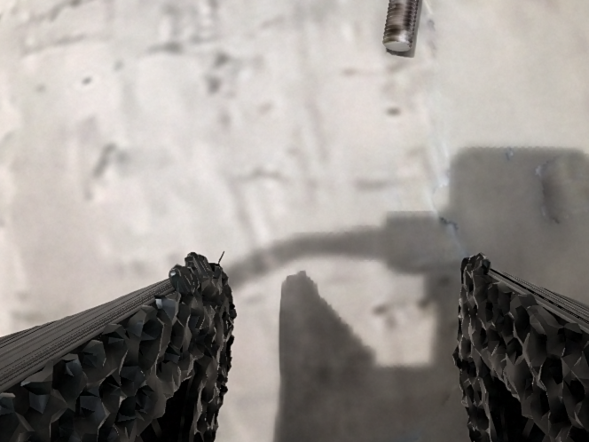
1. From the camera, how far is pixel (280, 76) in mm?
114
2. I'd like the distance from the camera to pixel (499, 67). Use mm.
108
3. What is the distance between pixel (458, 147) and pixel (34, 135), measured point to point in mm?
123
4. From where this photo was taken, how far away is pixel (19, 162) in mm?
122
